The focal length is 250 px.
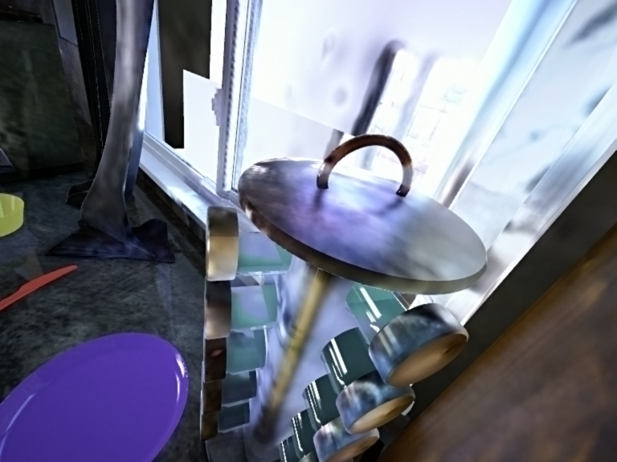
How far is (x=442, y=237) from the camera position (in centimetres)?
14.0

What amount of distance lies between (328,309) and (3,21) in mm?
878

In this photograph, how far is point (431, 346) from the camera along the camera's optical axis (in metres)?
0.107

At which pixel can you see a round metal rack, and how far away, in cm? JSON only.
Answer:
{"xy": [409, 226], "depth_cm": 13.8}

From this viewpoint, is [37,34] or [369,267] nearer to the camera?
[369,267]

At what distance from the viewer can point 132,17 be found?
367 millimetres

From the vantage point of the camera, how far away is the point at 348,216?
5.13 inches

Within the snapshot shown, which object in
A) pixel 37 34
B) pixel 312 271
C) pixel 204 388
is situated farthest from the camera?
pixel 37 34

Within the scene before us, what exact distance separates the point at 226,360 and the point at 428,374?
0.144 meters

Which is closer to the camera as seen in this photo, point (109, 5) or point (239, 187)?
point (239, 187)

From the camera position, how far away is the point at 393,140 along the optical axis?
14.9 centimetres

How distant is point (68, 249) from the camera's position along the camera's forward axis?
19.11 inches

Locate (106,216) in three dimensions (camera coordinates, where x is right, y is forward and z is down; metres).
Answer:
(-0.411, 0.504, -0.030)

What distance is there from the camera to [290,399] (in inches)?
7.86

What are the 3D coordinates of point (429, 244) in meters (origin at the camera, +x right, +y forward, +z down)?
(0.063, 0.129, 0.007)

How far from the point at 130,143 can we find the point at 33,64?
43.3 cm

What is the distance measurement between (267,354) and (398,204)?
0.506 feet

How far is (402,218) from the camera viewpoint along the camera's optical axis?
14.3 centimetres
